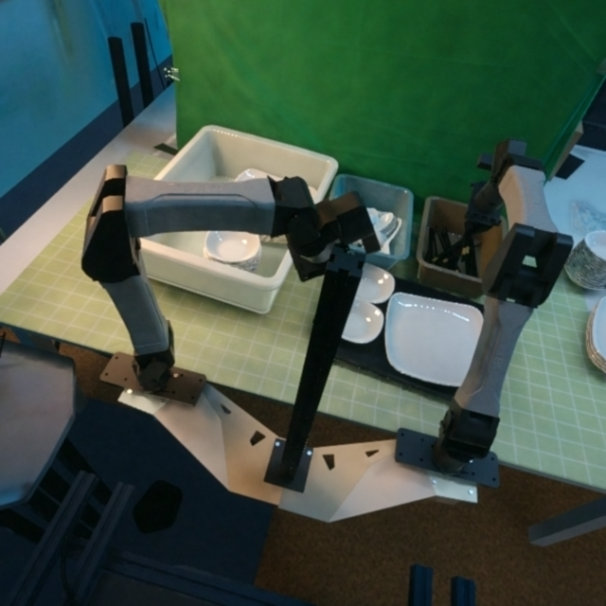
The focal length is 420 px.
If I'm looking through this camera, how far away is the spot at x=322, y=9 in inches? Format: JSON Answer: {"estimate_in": 37.5}
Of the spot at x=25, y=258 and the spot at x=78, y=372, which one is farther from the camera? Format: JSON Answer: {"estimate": "spot at x=78, y=372"}
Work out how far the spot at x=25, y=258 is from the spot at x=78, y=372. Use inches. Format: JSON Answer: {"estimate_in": 30.1}
